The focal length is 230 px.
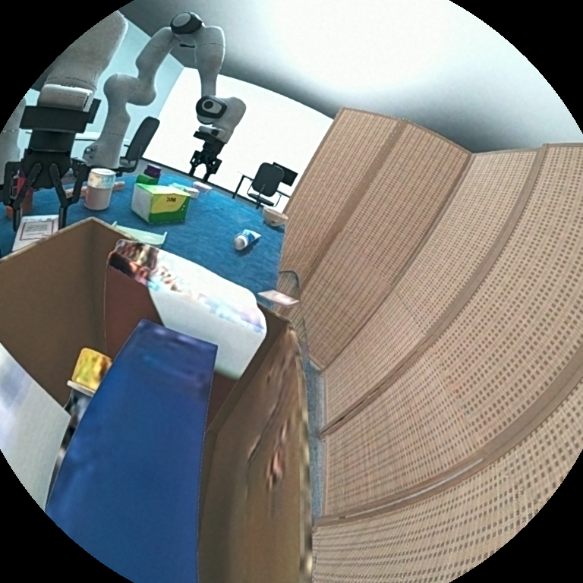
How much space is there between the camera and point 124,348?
68mm

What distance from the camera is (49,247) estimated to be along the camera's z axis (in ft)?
0.213

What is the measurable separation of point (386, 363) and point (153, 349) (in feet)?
3.281

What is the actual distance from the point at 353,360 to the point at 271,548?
125.0 cm

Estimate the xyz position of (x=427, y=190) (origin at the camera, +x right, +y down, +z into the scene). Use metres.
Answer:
(0.755, -0.564, 1.030)

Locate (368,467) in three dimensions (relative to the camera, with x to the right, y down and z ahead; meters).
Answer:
(0.281, 0.645, 0.626)

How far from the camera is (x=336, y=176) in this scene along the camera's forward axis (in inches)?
53.48

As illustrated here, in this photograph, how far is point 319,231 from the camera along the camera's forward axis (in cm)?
146.1

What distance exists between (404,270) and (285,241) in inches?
34.89

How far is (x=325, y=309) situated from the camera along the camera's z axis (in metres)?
1.498

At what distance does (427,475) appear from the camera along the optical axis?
40.6 centimetres

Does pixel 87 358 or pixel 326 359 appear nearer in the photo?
pixel 87 358

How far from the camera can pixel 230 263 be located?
0.491 metres

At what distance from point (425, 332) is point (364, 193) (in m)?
0.876

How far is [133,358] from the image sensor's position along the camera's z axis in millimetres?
67

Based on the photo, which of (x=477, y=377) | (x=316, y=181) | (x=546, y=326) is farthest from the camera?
(x=316, y=181)

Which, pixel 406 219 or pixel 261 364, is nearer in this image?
pixel 261 364
